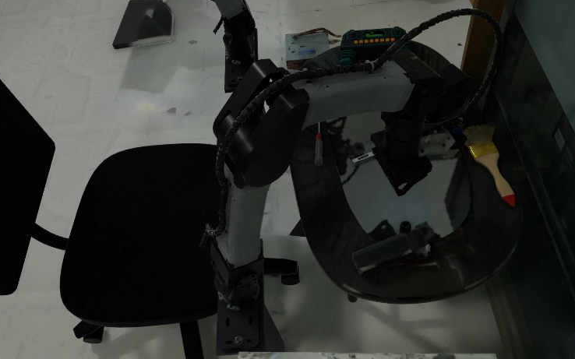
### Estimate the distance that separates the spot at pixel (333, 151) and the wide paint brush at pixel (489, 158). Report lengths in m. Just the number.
0.306

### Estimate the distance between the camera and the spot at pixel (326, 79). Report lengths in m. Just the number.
0.582

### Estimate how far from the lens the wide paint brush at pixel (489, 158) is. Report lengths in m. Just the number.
0.973

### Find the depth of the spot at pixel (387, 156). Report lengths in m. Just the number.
0.800

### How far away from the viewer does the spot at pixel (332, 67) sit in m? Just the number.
0.579

